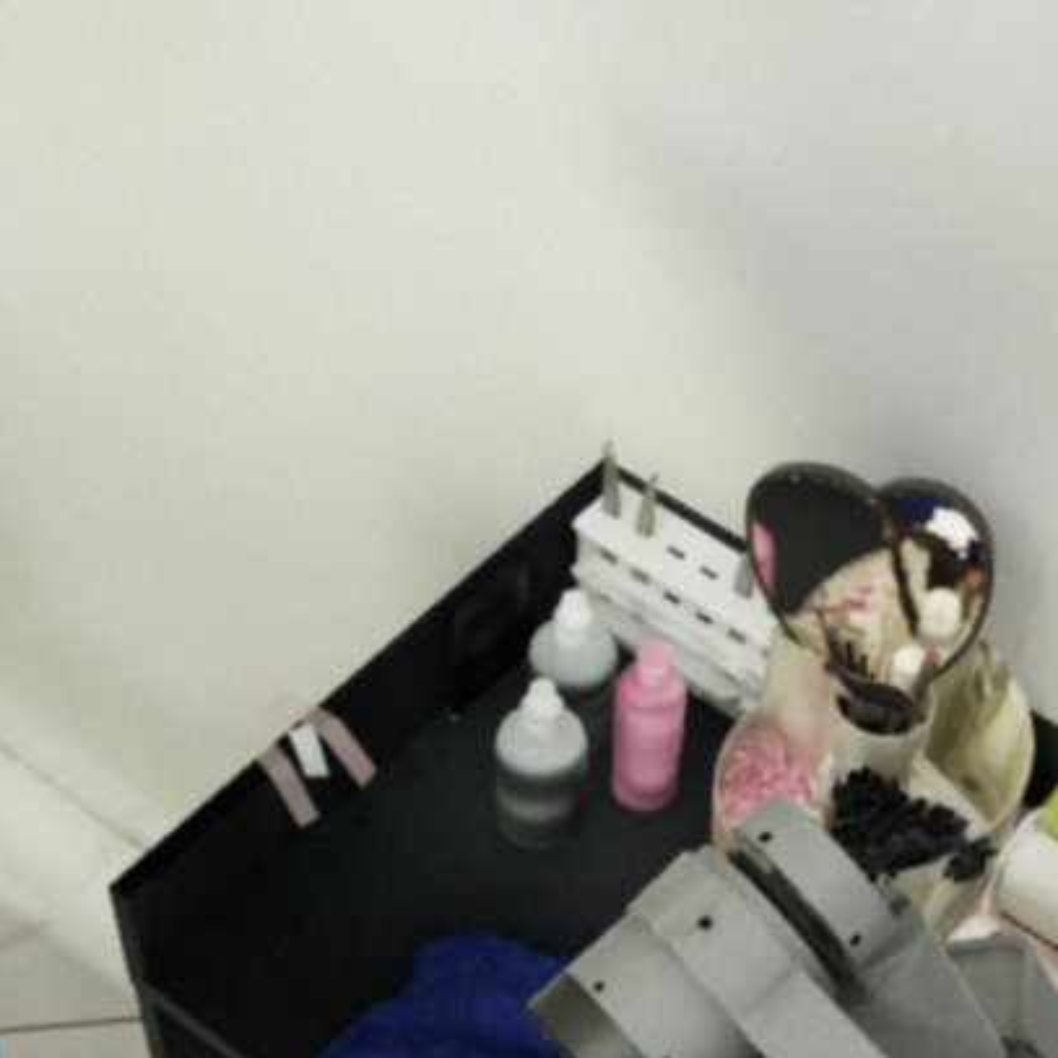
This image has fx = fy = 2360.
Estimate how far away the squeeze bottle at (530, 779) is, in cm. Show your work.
True size ≈ 4.3 cm
Opposite edges: (496, 779), (584, 779)
Size in the image = 584 - 496 = 88 px
Distance from the camera = focal length × true size / size in the image = 2360 × 4.3 / 88 = 115.3 cm
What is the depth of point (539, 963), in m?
1.124
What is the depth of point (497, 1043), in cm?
109.4
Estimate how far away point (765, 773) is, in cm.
118.4
